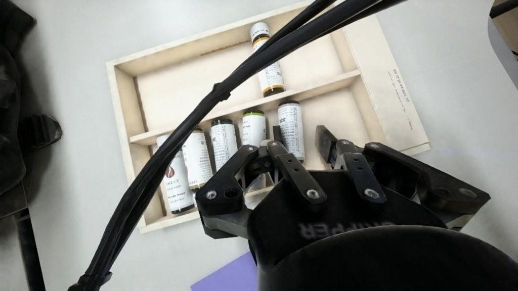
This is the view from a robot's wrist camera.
### If the end effector travels 2 cm straight along where it's pointed, does it stop short of pixel x=388, y=49?
yes

### Could you tell me how far to the left or right pixel x=421, y=86 is from the fingers? No need to be exact. Tell me briefly.
Should be 14 cm right.

### Pixel x=455, y=101 is the target. How far do I shift sideways and vertically to align? No need to be exact. Tell me briefly.
Move 18 cm right and 3 cm up.

### As seen by the hand camera, should the hand move up or down to line up on pixel x=388, y=49? Tell me briefly.
That's a move up.

### wrist view, how much up or down to line the jaws with pixel x=421, y=86? No need to be exact. Tell me briefly.
Looks like 4 cm up.

### In which lateral direction, left or right, does pixel x=388, y=49 sit relative to the gripper? Tell me briefly.
Right, that's it.

